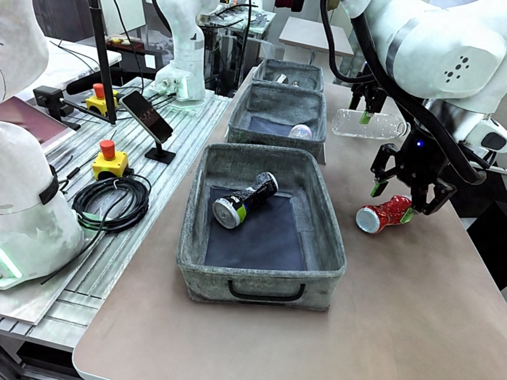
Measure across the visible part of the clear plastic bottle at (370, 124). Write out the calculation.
Real size: about 23.9 cm
Opposite edges: (331, 121), (410, 129)
Size in pixels = sqrt((410 - 331)^2 + (129 - 121)^2) = 79 px
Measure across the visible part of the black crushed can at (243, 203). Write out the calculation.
Real size: about 12.9 cm
Opposite edges: (217, 219), (277, 183)
Size in pixels = sqrt((277 - 217)^2 + (219 - 183)^2) = 70 px
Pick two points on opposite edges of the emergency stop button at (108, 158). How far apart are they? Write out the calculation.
Real size: about 8.3 cm
Opposite edges: (94, 161), (127, 156)
Size in pixels = sqrt((127 - 94)^2 + (161 - 156)^2) = 33 px
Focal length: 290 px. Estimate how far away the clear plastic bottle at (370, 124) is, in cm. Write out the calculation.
Depth = focal length * real size / size in pixels = 290 * 23.9 / 79 = 87.7 cm
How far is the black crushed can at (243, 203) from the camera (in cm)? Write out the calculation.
Depth = focal length * real size / size in pixels = 290 * 12.9 / 70 = 53.4 cm
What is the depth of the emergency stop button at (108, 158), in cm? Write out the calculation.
Depth = focal length * real size / size in pixels = 290 * 8.3 / 33 = 72.9 cm
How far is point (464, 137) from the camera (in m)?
0.411
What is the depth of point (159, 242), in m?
0.460
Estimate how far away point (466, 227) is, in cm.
202.2
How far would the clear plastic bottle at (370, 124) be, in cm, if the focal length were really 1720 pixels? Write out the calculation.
Depth = focal length * real size / size in pixels = 1720 * 23.9 / 79 = 520.4 cm
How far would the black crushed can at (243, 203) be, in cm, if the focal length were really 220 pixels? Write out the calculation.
Depth = focal length * real size / size in pixels = 220 * 12.9 / 70 = 40.5 cm
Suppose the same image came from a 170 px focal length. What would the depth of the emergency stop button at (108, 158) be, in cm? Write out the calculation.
Depth = focal length * real size / size in pixels = 170 * 8.3 / 33 = 42.8 cm
